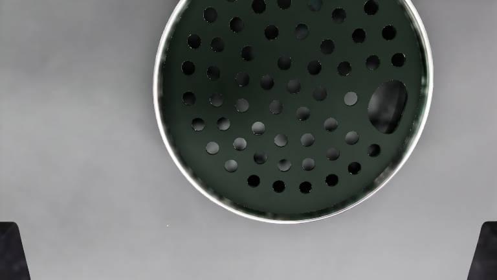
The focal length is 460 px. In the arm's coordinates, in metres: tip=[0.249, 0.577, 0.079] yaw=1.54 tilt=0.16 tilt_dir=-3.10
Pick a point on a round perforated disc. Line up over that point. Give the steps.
Round perforated disc: at (182, 116)
Going straight down, the gripper lands at: (251, 160)
Error right in the image ≈ -0.023 m
Error up in the image ≈ 0.014 m
Image right, in the arm's axes = (cos(yaw), sin(yaw)) = (cos(1.54), sin(1.54)) = (0.031, 1.000)
Image up, in the arm's axes = (-sin(yaw), cos(yaw)) = (-1.000, 0.031)
Move = error right × image right + error up × image up = -0.023 × (0.031, 1.000) + 0.014 × (-1.000, 0.031) = (-0.015, -0.023) m
Target = tip + move = (0.249, 0.577) + (-0.015, -0.023) = (0.234, 0.554) m
Length of the move = √((-0.015)² + (-0.023)²) = 0.027 m
Lined up already (within 0.02 m)? 0.027 ≥ 0.02, so no
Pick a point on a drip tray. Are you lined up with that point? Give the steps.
Drip tray: at (415, 24)
Going straight down, the gripper lands at: (251, 160)
Error right in the image ≈ 0.050 m
Error up in the image ≈ 0.045 m
Image right, in the arm's axes = (cos(yaw), sin(yaw)) = (cos(1.54), sin(1.54)) = (0.031, 1.000)
Image up, in the arm's axes = (-sin(yaw), cos(yaw)) = (-1.000, 0.031)
Move = error right × image right + error up × image up = 0.050 × (0.031, 1.000) + 0.045 × (-1.000, 0.031) = (-0.043, 0.051) m
Target = tip + move = (0.249, 0.577) + (-0.043, 0.051) = (0.206, 0.628) m
Length of the move = √((-0.043)² + 0.051²) = 0.067 m
Lined up (within 0.02 m)? 0.067 ≥ 0.02, so no
